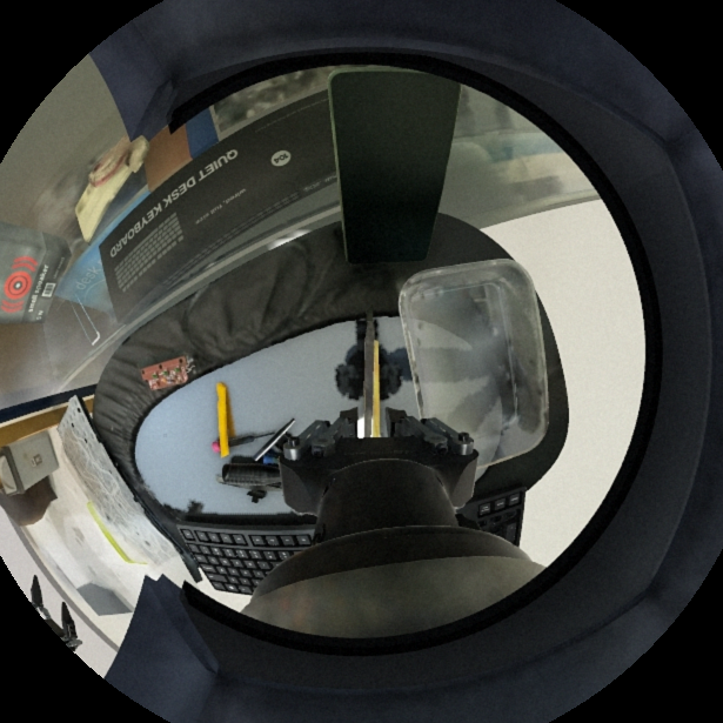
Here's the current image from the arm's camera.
Question: Is the black screwdriver near (x=235, y=475) further back in the scene than the phone near (x=372, y=125)?
Answer: Yes.

Question: Range to the patterned membrane sheet near (x=119, y=516), in inches? Reply in plain English.
Answer: Roughly 10.4 inches from the viewpoint.

Question: the depth at the clear plastic tub near (x=449, y=318), in inches? Reply in plain English.
Answer: Somewhere near 9.4 inches.

Question: Let me know the depth of the dark wrinkled fabric near (x=248, y=296). [inches] Reply in plain English.
Answer: Approximately 9.6 inches.

Question: Work out how far the yellow grey utility knife near (x=373, y=363) is from the camera's viewpoint. [inches] Reply in plain English.
Answer: About 9.8 inches.

Question: Camera-to-surface at (x=352, y=488) range, in inches? Reply in plain English.
Answer: 3.1 inches from the camera.

